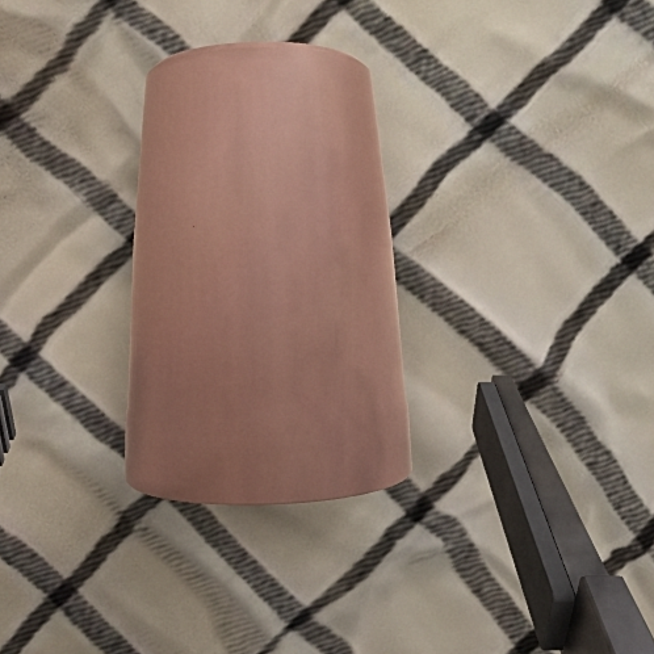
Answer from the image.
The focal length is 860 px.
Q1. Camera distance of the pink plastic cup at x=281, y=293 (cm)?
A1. 19.2 centimetres

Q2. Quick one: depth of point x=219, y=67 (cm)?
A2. 19.5 centimetres

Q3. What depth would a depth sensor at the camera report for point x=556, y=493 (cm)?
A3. 13.9 centimetres

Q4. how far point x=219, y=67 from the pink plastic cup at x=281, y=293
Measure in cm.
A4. 5.4 centimetres

